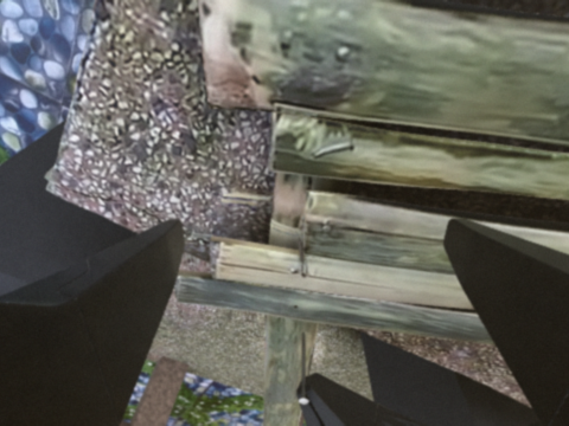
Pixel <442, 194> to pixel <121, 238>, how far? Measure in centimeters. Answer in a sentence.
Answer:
I get 25.0 cm.
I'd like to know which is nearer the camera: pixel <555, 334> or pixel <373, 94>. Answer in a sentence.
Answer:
Pixel <555, 334> is closer.
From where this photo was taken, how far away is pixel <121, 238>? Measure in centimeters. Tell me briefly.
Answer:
Depth: 28.5 cm.
